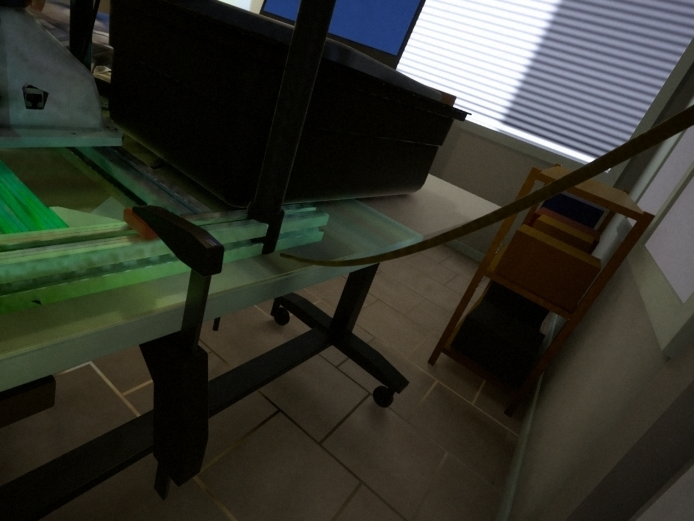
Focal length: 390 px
Is the point at (174, 71) more in the foreground than the point at (355, 140)? Reply YES or NO.
=> YES
Compared to the point at (26, 277), how much farther from the lens is the point at (113, 414)? Round it.
=> Roughly 77 centimetres farther from the camera.
Guess how far the point at (181, 338) is from the lens. Round it.
=> It's 31 centimetres away.
The point at (450, 122) is how far from the camera? Round it.
=> 79 centimetres or so.
Along the viewing direction, how far away is the point at (21, 354)? Round it.
=> Approximately 23 centimetres.
